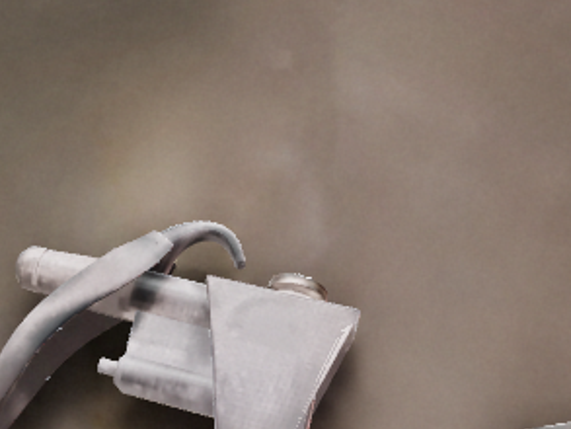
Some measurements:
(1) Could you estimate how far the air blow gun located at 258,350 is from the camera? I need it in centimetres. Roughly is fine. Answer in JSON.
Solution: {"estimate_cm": 20}
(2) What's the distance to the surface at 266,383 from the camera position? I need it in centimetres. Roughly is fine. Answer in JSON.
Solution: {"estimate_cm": 20}
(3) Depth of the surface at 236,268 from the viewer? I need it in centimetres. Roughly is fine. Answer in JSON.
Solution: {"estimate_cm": 23}
